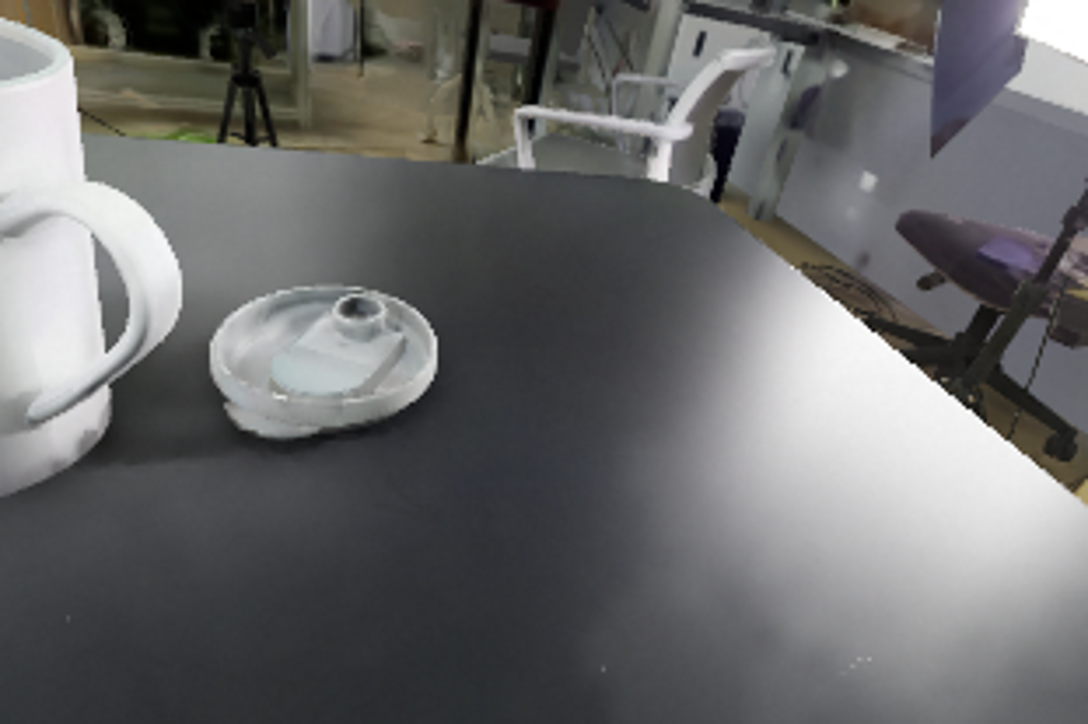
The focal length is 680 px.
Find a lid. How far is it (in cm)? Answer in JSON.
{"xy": [320, 337], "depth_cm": 29.6}
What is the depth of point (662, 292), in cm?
42.9
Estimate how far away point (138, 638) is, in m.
0.182
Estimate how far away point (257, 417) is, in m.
0.248
